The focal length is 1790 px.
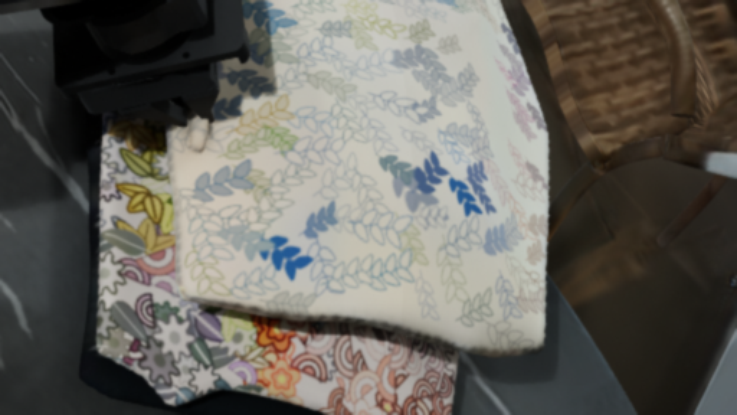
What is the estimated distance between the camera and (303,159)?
3.299 feet

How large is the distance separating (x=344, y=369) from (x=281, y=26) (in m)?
0.212

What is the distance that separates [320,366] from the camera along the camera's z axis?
107.8 cm

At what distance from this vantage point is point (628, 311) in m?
2.703

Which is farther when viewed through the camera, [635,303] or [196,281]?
[635,303]

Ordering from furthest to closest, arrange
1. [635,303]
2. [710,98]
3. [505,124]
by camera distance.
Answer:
[635,303] > [710,98] > [505,124]

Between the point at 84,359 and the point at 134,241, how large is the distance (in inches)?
2.92

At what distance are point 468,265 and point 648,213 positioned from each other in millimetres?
1861

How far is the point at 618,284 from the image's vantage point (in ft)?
8.918

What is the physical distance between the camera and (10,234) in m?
1.055

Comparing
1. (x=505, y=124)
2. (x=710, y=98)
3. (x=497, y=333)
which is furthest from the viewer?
(x=710, y=98)

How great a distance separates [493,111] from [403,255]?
13.3 cm

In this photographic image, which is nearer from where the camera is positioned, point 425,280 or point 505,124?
point 425,280

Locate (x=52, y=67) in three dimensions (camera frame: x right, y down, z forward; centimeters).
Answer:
(-20.1, -8.9, 113.6)

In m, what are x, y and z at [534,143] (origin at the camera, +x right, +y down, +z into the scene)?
(0.106, -0.041, 1.137)

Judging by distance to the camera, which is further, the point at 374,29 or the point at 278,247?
the point at 374,29

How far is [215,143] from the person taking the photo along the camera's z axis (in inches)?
39.75

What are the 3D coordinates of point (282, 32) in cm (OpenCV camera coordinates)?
(-5.0, -10.3, 104.7)

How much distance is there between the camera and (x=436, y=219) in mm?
1027

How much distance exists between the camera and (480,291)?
3.407 ft

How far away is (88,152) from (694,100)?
3.823ft

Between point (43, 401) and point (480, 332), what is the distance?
253 mm

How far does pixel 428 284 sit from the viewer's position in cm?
102.2
